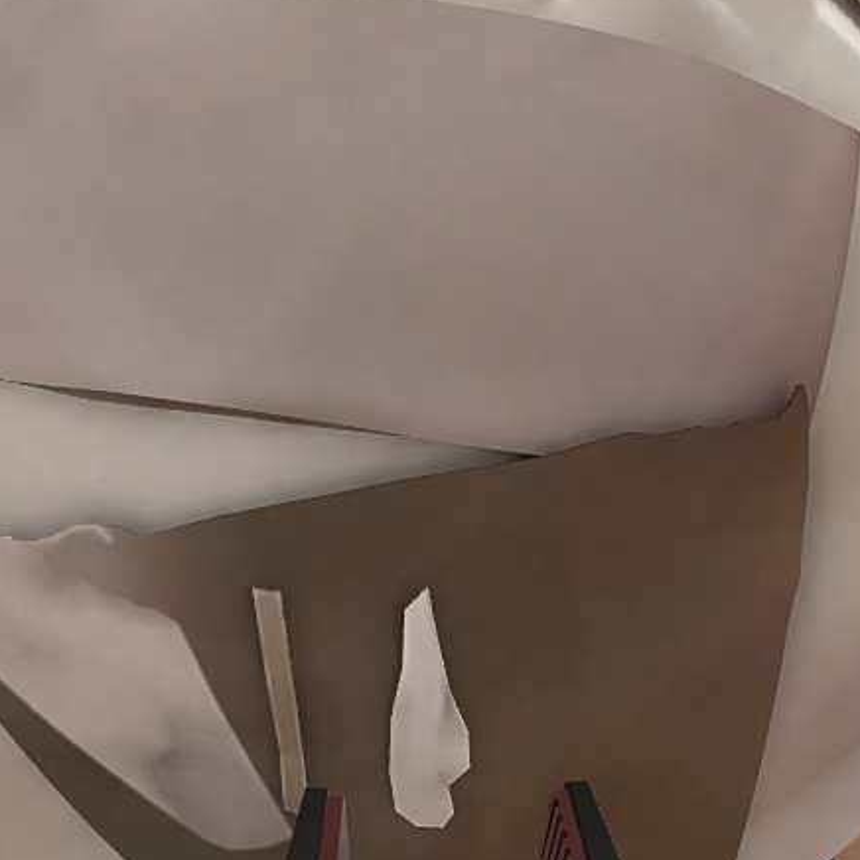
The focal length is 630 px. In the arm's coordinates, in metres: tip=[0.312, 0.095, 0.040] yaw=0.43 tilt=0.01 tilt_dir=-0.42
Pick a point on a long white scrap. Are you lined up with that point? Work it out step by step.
Long white scrap: at (434, 716)
Where the gripper would land: (439, 726)
Offset right in the picture ≈ -0.001 m
Offset up in the picture ≈ 0.004 m
Picture right, in the arm's axes = (cos(yaw), sin(yaw)) = (cos(0.43), sin(0.43)) = (0.909, 0.417)
Picture up, in the arm's axes = (-sin(yaw), cos(yaw)) = (-0.417, 0.909)
Move = offset right · picture right + offset up · picture up = -0.001 · (0.909, 0.417) + 0.004 · (-0.417, 0.909) = (-0.003, 0.003) m
New position = tip + move = (0.312, 0.095) + (-0.003, 0.003) = (0.309, 0.098) m
Distance to move = √((-0.003)² + 0.003²) = 0.004 m
Lined up (within 0.02 m)? 0.004 < 0.02, so yes
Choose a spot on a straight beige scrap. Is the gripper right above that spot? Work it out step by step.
Straight beige scrap: at (279, 701)
Where the gripper would land: (439, 726)
Offset right in the picture ≈ -0.038 m
Offset up in the picture ≈ 0.008 m
Picture right, in the arm's axes = (cos(yaw), sin(yaw)) = (cos(0.43), sin(0.43)) = (0.909, 0.417)
Picture up, in the arm's axes = (-sin(yaw), cos(yaw)) = (-0.417, 0.909)
Move = offset right · picture right + offset up · picture up = -0.038 · (0.909, 0.417) + 0.008 · (-0.417, 0.909) = (-0.038, -0.009) m
New position = tip + move = (0.312, 0.095) + (-0.038, -0.009) = (0.274, 0.086) m
Distance to move = √((-0.038)² + (-0.009)²) = 0.039 m
Lined up (within 0.02 m)? 0.039 ≥ 0.02, so no
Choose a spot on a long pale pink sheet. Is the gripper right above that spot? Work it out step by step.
Long pale pink sheet: at (62, 125)
Where the gripper would land: (439, 726)
Offset right in the picture ≈ -0.079 m
Offset up in the picture ≈ 0.139 m
Picture right, in the arm's axes = (cos(yaw), sin(yaw)) = (cos(0.43), sin(0.43)) = (0.909, 0.417)
Picture up, in the arm's axes = (-sin(yaw), cos(yaw)) = (-0.417, 0.909)
Move = offset right · picture right + offset up · picture up = -0.079 · (0.909, 0.417) + 0.139 · (-0.417, 0.909) = (-0.130, 0.093) m
New position = tip + move = (0.312, 0.095) + (-0.130, 0.093) = (0.182, 0.188) m
Distance to move = √((-0.130)² + 0.093²) = 0.160 m
Lined up (within 0.02 m)? 0.160 ≥ 0.02, so no
